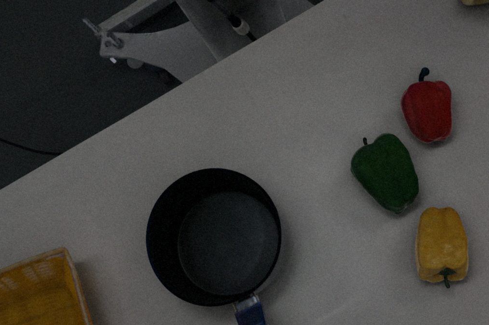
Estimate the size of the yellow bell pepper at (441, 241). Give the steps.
True size ≈ 9.2 cm
Endpoints: (441, 207), (441, 280)
Size in pixels = 280 − 207 = 73 px
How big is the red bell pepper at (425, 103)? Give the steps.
True size ≈ 9.6 cm
Endpoints: (424, 67), (427, 143)
Size in pixels = √((427 − 424)² + (143 − 67)²) = 76 px
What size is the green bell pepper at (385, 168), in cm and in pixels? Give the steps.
True size ≈ 9.2 cm
Endpoints: (363, 146), (415, 198)
Size in pixels = √((415 − 363)² + (198 − 146)²) = 74 px
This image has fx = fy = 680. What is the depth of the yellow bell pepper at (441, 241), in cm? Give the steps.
Depth = focal length × true size / size in pixels = 680 × 9.2 / 73 = 85.7 cm
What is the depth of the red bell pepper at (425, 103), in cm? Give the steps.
Depth = focal length × true size / size in pixels = 680 × 9.6 / 76 = 85.9 cm
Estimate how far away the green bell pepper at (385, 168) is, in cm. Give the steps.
Depth = focal length × true size / size in pixels = 680 × 9.2 / 74 = 84.5 cm
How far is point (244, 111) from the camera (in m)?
0.93
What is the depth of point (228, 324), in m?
0.90
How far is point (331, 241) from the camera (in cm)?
89.5
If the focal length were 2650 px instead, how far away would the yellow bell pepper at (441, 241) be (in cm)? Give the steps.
Depth = focal length × true size / size in pixels = 2650 × 9.2 / 73 = 334.0 cm
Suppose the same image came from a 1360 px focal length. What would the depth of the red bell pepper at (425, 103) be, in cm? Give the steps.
Depth = focal length × true size / size in pixels = 1360 × 9.6 / 76 = 171.8 cm
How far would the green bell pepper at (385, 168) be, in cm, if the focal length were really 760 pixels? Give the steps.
Depth = focal length × true size / size in pixels = 760 × 9.2 / 74 = 94.5 cm
